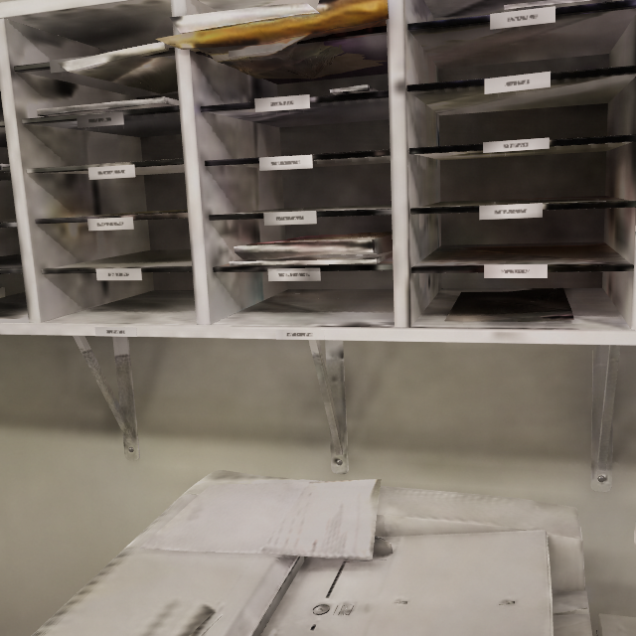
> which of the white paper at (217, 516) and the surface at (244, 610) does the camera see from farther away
The white paper at (217, 516) is further.
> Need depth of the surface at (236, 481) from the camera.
I'd estimate 102.7 cm.
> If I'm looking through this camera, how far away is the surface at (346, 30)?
About 76.1 cm from the camera.
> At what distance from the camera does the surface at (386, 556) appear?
Roughly 85.6 cm.
